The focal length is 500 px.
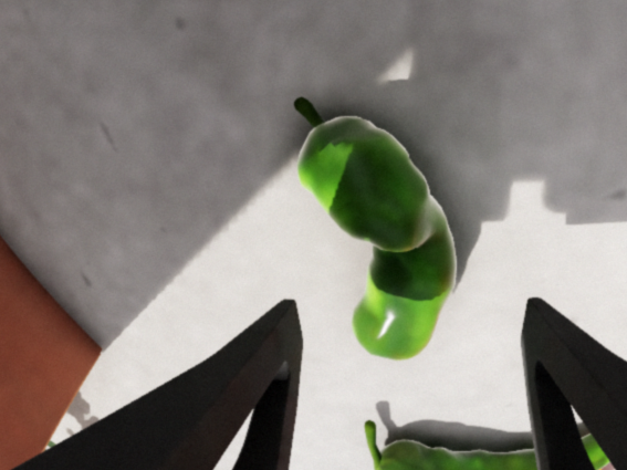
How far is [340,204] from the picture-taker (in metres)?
0.105

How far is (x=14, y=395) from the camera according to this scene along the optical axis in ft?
0.468

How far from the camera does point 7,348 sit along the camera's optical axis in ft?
0.485

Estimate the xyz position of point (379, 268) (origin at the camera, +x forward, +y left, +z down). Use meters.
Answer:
(0.124, -0.017, 0.008)

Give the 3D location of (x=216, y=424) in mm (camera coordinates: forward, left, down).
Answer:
(68, 15, 27)

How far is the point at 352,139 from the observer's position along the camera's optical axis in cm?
10.3

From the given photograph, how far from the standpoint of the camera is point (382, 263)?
12.3cm

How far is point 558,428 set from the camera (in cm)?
8.7

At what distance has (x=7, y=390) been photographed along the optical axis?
14.1 cm

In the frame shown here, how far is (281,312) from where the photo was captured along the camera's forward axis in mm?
104

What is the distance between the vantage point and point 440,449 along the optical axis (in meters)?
0.181
